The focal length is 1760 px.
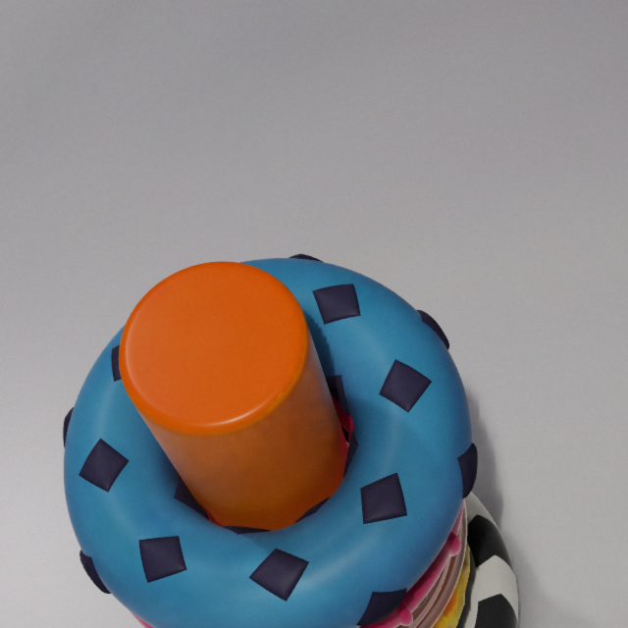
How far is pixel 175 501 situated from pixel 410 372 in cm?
6.1

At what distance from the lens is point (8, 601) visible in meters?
0.56

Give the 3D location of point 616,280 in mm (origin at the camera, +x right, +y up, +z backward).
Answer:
(98, 11, -570)

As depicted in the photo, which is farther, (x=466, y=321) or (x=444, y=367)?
(x=466, y=321)

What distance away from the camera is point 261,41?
645 mm

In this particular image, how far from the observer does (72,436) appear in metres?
0.41

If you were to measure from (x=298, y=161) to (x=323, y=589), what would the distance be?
26.3cm

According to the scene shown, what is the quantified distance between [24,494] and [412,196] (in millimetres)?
164

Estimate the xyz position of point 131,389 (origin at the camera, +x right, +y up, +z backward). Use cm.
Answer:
(-3.8, -1.5, -36.2)

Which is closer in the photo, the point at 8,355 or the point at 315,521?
the point at 315,521

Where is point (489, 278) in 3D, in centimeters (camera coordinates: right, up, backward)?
(5.8, 1.2, -57.9)

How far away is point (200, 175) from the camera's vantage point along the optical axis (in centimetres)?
62.1

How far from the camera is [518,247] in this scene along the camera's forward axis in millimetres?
583

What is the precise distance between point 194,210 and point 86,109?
0.07m

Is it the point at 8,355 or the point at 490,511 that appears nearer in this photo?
the point at 490,511

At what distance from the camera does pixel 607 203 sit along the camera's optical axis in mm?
584

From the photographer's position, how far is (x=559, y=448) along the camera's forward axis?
0.55 meters

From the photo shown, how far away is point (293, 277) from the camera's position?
0.41 metres

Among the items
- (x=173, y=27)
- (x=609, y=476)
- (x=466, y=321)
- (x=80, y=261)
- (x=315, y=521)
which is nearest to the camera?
(x=315, y=521)

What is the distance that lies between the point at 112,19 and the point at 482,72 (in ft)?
0.47

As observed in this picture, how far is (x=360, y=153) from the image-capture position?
2.010 ft

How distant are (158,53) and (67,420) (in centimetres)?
26.5

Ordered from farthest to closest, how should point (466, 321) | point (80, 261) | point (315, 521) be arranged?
point (80, 261), point (466, 321), point (315, 521)
